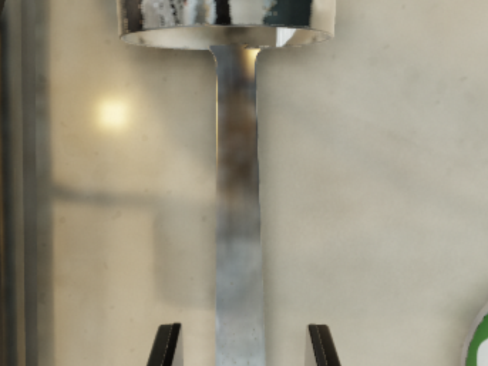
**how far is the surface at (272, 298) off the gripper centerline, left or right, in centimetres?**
right 1.1 centimetres

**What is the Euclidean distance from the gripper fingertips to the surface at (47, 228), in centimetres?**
8.0 centimetres

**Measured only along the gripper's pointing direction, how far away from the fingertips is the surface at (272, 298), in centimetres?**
3.7 centimetres

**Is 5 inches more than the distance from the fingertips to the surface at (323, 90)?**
yes

